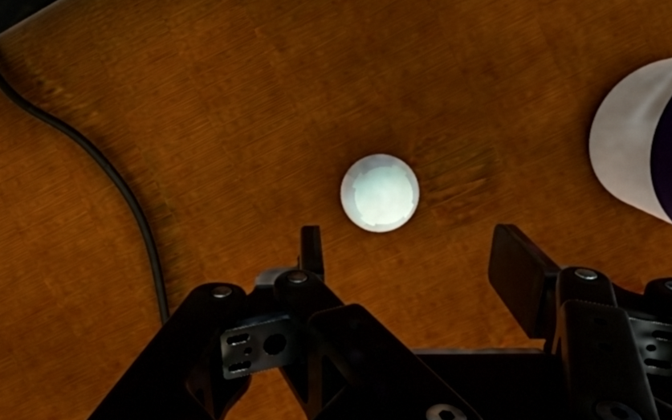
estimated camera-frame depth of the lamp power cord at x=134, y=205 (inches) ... 9.8
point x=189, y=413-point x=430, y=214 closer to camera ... point x=189, y=413
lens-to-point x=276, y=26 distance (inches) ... 10.0
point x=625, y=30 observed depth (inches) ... 9.7
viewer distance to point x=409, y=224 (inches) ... 10.3
